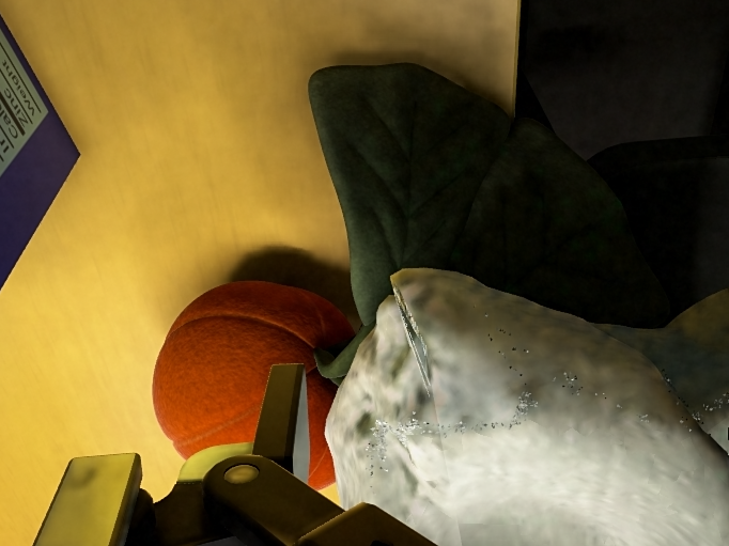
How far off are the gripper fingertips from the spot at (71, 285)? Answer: I estimate 7.6 inches.
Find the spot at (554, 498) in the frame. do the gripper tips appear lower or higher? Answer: In the frame, the gripper tips appear higher than the spot at (554, 498).
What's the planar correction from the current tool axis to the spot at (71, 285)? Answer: Move the gripper 5.7 inches left and 1.0 inches down.
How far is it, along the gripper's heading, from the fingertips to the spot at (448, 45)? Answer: 3.7 inches along the approach axis.
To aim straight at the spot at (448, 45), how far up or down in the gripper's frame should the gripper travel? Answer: Just 2.7 inches up.
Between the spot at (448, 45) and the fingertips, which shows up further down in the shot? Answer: The fingertips are further down in the shot.
